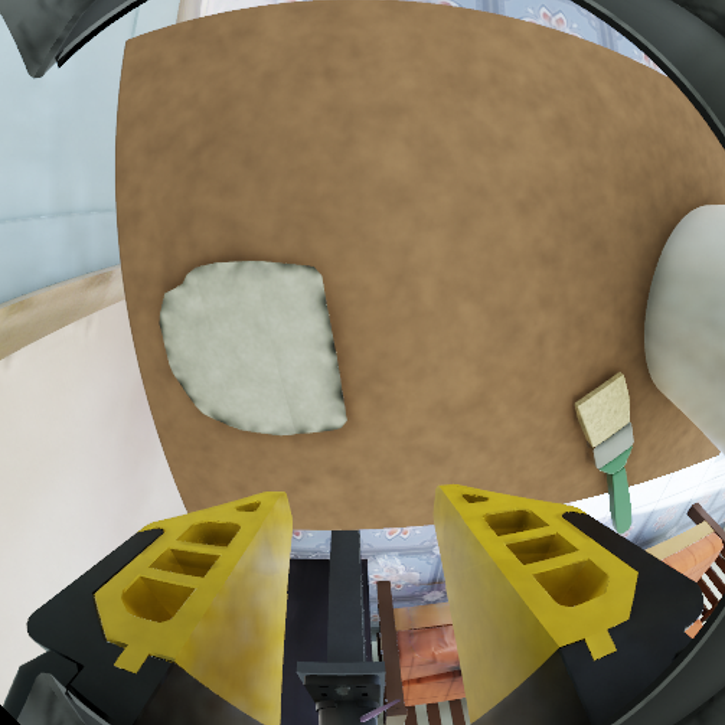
In this image, the depth of the point at (59, 202) is roughly 399 mm.
In this image, the depth of the paint brush at (597, 424) is roughly 218 mm.
In this image, the depth of the armchair at (392, 685) is roughly 906 mm.
In this image, the depth of the off-white irregular sheet at (254, 310) is roughly 188 mm.
In this image, the depth of the point at (670, 189) is roughly 162 mm.
